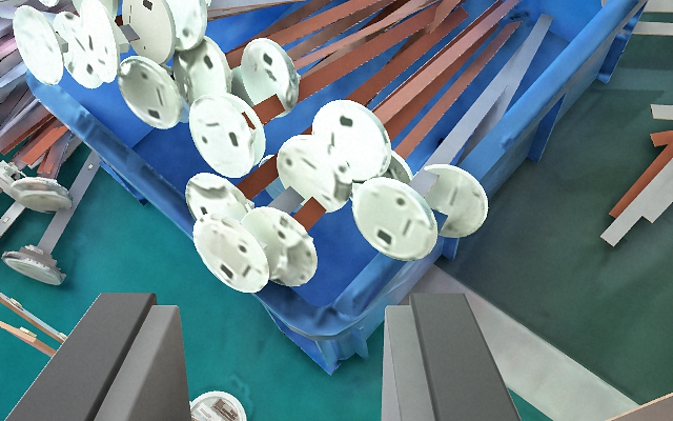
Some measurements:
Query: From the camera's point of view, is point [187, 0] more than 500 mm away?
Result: No.
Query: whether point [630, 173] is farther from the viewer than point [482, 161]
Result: Yes.
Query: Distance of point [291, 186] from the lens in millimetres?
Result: 323 mm.
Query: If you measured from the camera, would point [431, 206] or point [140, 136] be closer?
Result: Point [431, 206].
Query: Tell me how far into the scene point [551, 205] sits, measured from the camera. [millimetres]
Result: 450 mm.
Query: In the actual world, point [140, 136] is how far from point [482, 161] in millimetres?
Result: 282 mm.
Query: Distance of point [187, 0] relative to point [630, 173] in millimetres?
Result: 326 mm.
